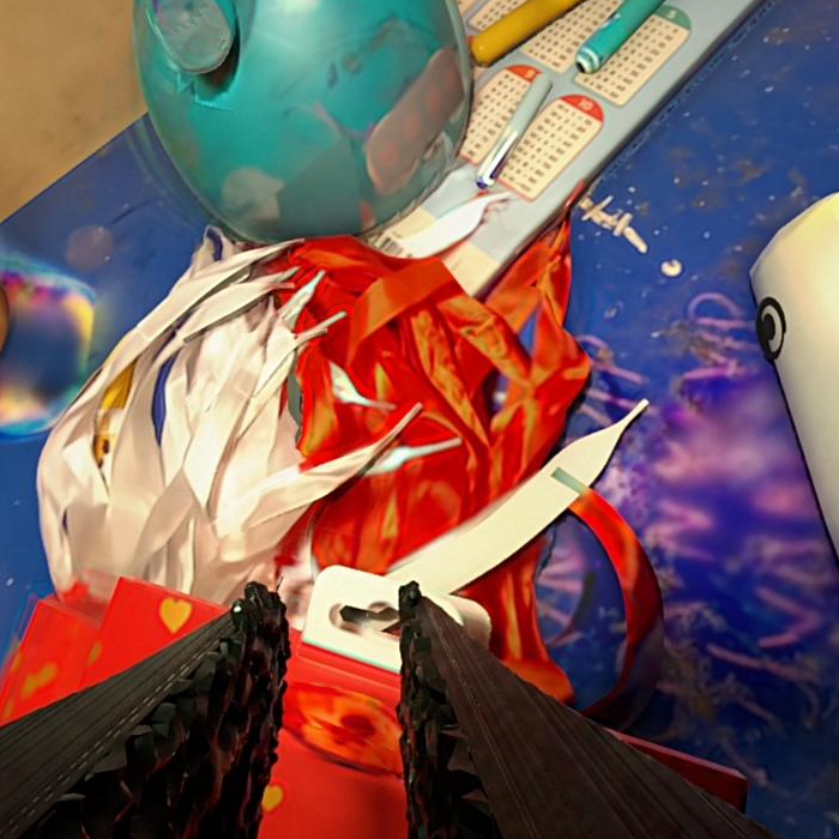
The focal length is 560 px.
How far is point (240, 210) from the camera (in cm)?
24.5
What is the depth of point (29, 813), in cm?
3.0
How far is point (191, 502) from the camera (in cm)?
22.5
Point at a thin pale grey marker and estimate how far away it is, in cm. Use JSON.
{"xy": [538, 92], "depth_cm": 25.8}
